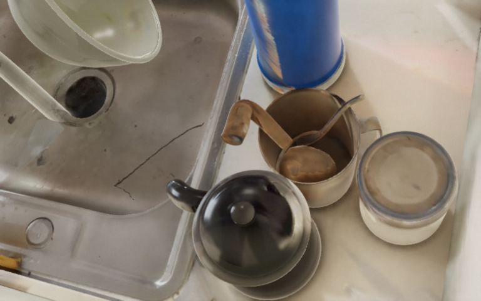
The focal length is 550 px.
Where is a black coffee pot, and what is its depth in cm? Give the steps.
Location: (273, 218)
Edges: (197, 254), (305, 200)
Size in pixels = √((305 - 197)² + (254 - 200)²) = 121 px
Actual size ≈ 11.9 cm
Depth = focal length · actual size / size in pixels = 550 · 11.9 / 121 = 54.1 cm
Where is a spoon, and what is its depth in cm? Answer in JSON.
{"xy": [324, 130], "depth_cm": 63.1}
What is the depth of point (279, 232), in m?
0.52
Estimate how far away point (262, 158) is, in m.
0.71
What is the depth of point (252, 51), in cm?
76.9
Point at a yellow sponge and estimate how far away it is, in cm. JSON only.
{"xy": [12, 263], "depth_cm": 69.8}
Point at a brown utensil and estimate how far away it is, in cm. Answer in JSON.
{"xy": [246, 110], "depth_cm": 58.5}
